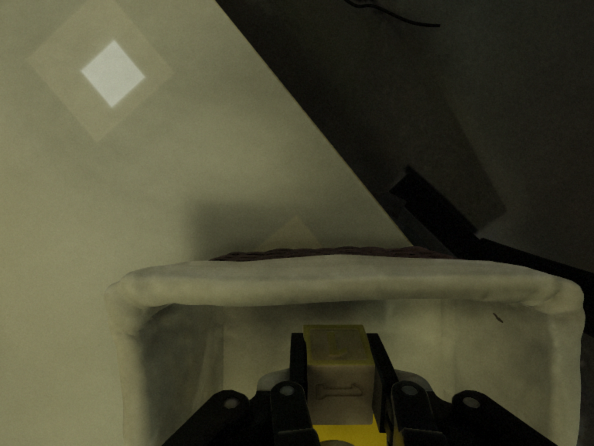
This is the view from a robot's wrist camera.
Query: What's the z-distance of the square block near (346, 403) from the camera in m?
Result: 0.144
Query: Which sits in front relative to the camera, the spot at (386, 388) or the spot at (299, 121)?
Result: spot at (386, 388)
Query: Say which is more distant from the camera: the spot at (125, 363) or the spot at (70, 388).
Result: spot at (70, 388)
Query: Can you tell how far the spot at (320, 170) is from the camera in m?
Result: 0.215
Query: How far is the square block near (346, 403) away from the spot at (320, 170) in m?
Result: 0.129
